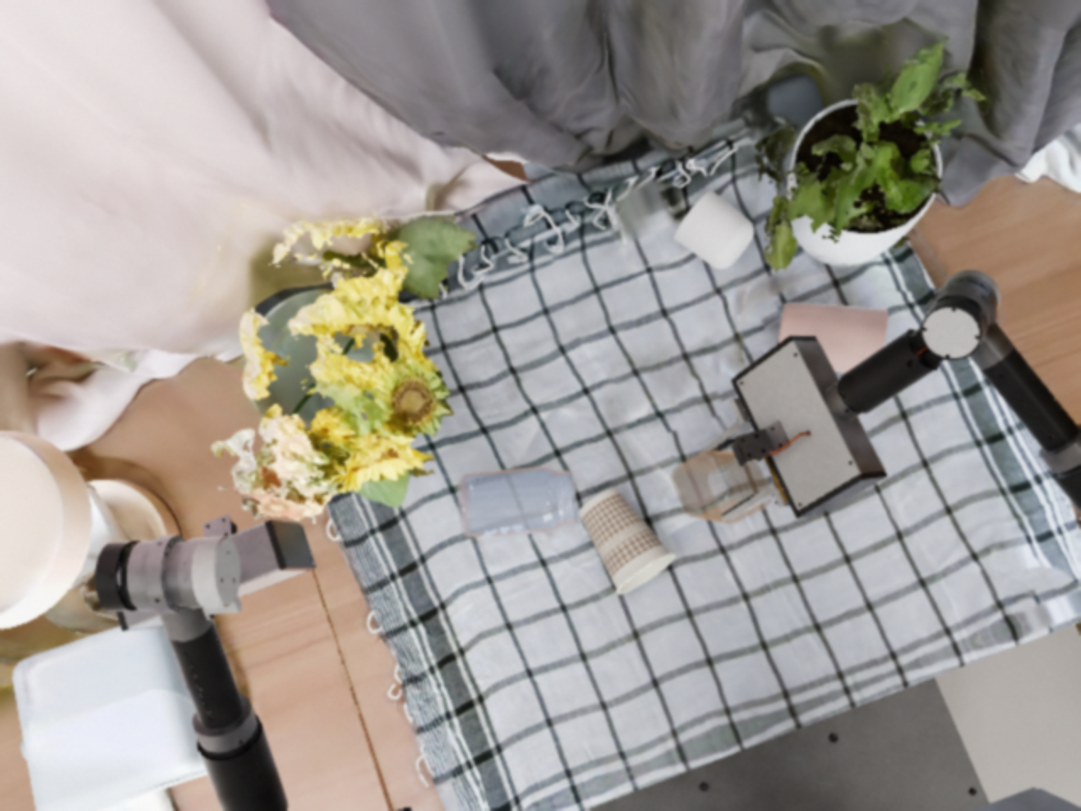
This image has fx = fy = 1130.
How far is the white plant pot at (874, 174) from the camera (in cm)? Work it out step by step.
Real span ≈ 24.7 cm
Endpoints: (765, 232), (991, 95)
Span in the image = √((991 − 765)² + (232 − 95)²) = 264 px
Distance = focal length × real span / span in the image = 1130 × 24.7 / 264 = 105.7 cm
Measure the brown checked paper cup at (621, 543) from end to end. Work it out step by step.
Real span ≈ 11.2 cm
Endpoints: (588, 502), (650, 578)
Span in the image = √((650 − 588)² + (578 − 502)²) = 98 px
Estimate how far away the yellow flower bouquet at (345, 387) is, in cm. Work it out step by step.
Real span ≈ 31.2 cm
Endpoints: (305, 516), (400, 216)
Span in the image = √((400 − 305)² + (516 − 216)²) = 315 px
Distance = focal length × real span / span in the image = 1130 × 31.2 / 315 = 111.9 cm
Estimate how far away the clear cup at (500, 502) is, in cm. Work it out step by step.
Real span ≈ 12.5 cm
Endpoints: (457, 506), (575, 496)
Span in the image = √((575 − 457)² + (506 − 496)²) = 118 px
Distance = focal length × real span / span in the image = 1130 × 12.5 / 118 = 119.7 cm
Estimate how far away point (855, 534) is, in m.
1.213
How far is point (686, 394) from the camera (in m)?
1.259
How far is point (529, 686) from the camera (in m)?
1.221
